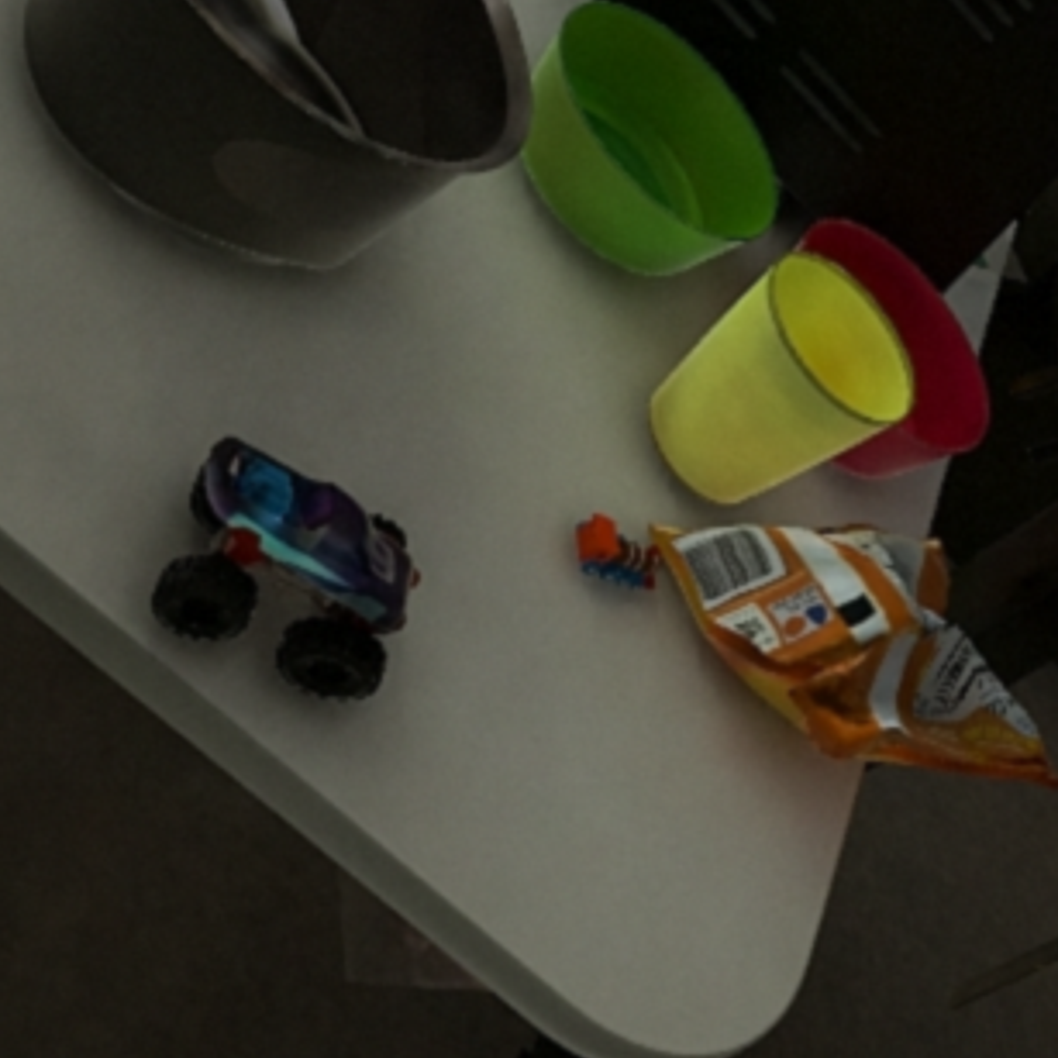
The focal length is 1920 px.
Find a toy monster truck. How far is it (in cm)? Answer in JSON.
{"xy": [315, 515], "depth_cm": 53.6}
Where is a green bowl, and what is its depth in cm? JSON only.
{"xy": [618, 91], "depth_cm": 84.5}
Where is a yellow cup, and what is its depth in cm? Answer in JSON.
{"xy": [777, 411], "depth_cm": 70.8}
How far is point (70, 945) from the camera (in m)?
1.30
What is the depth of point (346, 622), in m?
0.55
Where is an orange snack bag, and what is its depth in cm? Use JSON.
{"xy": [804, 635], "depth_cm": 69.2}
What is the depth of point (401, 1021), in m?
1.46
